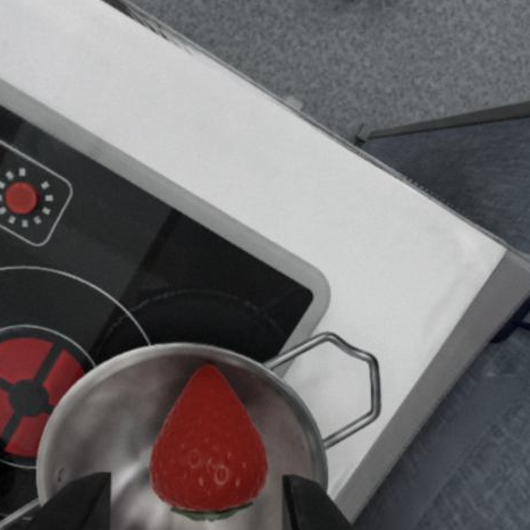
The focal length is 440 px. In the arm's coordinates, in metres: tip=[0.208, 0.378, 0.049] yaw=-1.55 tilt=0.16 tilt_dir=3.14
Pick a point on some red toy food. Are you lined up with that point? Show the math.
Red toy food: at (199, 477)
Where the gripper would land: (195, 492)
Error right in the image ≈ 0.001 m
Error up in the image ≈ 0.004 m
Image right, in the arm's axes = (cos(yaw), sin(yaw)) = (cos(-1.55), sin(-1.55)) = (0.021, -1.000)
Image up, in the arm's axes = (-sin(yaw), cos(yaw)) = (1.000, 0.021)
Move = error right × image right + error up × image up = 0.001 × (0.021, -1.000) + 0.004 × (1.000, 0.021) = (0.004, -0.001) m
Goal = tip + move = (0.208, 0.378) + (0.004, -0.001) = (0.212, 0.377) m
Length of the move = √(0.004² + (-0.001)²) = 0.004 m
Lined up (within 0.02 m)? 0.004 < 0.02, so yes
